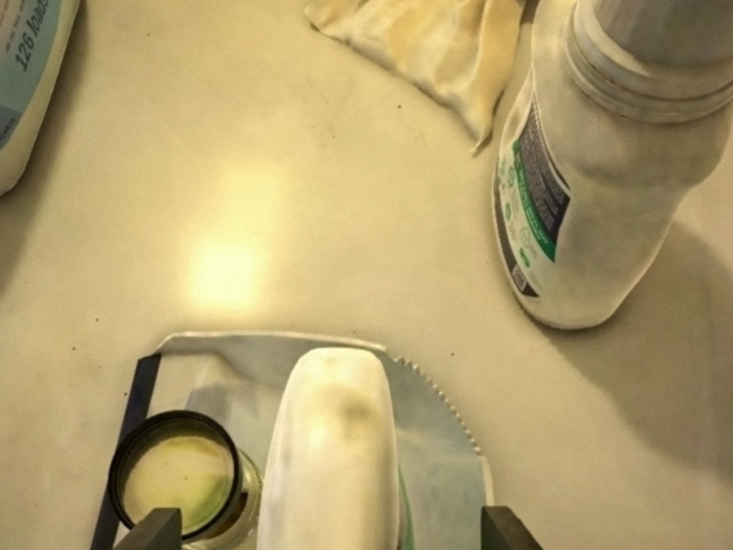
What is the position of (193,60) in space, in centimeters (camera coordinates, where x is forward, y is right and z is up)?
(52.9, -12.2, 15.0)

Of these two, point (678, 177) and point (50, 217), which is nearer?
point (678, 177)

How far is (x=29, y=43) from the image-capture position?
18.86 inches

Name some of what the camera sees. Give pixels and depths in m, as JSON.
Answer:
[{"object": "napkin", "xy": [477, 55], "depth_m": 0.500}, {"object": "black-rimmed lid", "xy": [188, 471], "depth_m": 0.296}, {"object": "small white detergent bottle", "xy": [563, 261], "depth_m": 0.379}]

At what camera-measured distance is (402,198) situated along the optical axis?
0.480 metres

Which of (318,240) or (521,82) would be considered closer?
(318,240)

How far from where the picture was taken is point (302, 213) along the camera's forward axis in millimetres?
475

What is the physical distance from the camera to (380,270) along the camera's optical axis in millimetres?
458

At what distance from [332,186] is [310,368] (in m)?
0.330

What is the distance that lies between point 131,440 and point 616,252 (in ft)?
0.775

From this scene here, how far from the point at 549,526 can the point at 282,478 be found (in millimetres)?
287

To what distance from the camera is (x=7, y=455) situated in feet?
1.337

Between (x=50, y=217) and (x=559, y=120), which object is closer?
(x=559, y=120)

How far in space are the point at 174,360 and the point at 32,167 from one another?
0.174 meters

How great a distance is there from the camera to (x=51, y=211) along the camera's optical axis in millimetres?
475

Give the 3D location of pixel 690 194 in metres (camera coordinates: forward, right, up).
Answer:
(0.481, 0.204, 0.050)

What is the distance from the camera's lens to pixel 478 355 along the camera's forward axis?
17.08 inches

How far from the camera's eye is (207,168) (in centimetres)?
49.0
